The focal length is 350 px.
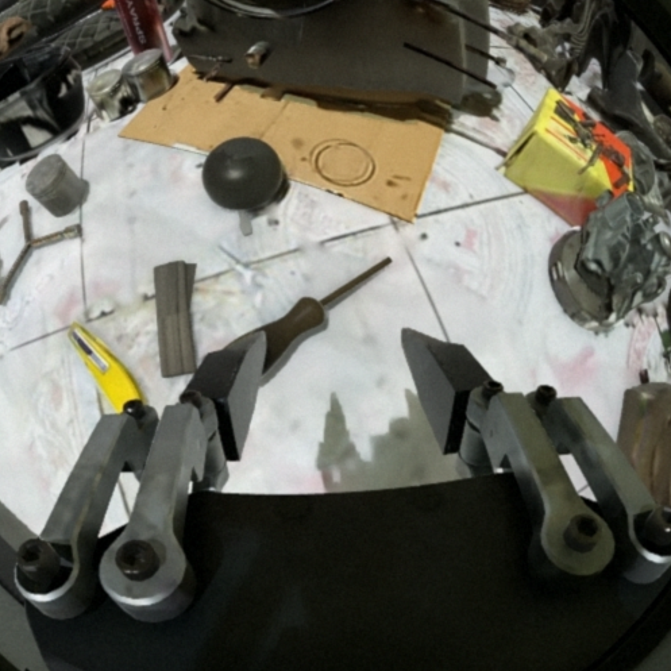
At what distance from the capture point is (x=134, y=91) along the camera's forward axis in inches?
12.97

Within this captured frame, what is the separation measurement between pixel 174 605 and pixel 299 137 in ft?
1.27

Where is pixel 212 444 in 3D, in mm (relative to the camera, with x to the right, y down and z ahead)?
(-27, 25, 73)

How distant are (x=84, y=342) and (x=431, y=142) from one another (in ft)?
1.34

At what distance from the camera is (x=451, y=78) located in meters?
0.31

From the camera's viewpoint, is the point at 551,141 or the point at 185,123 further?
the point at 185,123

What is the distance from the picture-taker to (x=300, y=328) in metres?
0.27

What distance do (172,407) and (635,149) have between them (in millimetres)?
596

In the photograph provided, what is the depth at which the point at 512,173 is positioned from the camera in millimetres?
334

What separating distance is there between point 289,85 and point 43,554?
467 mm

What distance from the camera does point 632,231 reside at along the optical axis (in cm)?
23.2

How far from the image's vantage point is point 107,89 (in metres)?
0.29

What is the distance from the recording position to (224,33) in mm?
264

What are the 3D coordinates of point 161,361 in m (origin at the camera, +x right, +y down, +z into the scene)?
(-0.141, 0.022, 0.264)

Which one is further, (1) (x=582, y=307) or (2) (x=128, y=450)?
(1) (x=582, y=307)

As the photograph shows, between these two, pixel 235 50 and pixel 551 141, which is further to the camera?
pixel 235 50

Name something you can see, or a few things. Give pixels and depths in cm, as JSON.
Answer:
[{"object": "dark grey dome", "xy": [259, 169], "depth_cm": 28.3}, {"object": "dark grey block", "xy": [176, 353], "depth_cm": 26.5}, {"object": "black round container", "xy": [46, 114], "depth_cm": 26.9}, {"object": "small piston", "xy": [149, 77], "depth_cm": 31.6}, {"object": "brown cardboard sheet", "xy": [403, 139], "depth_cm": 34.0}]

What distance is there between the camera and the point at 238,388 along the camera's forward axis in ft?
0.29
